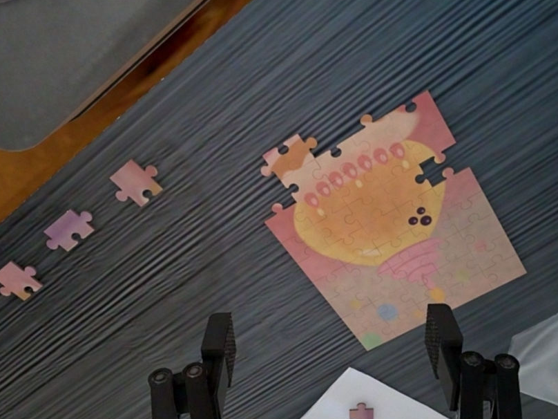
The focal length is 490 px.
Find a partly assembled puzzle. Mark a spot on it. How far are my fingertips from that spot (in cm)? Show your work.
Where the fingertips would meet: at (330, 330), depth: about 17.8 cm
Partly assembled puzzle: at (353, 227), depth: about 25.8 cm
Ahead = object depth - fingertip depth = 25.8 - 17.8 = 8.0 cm
Right of the fingertips: about 1.5 cm
Down from the fingertips: about -3.2 cm
Straight-line distance = sqrt(ahead^2 + right^2 + down^2) = sqrt(8.0^2 + 1.5^2 + (-3.2)^2) = 8.7 cm
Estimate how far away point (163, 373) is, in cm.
15.1
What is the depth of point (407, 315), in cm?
28.6
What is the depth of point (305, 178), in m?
0.245
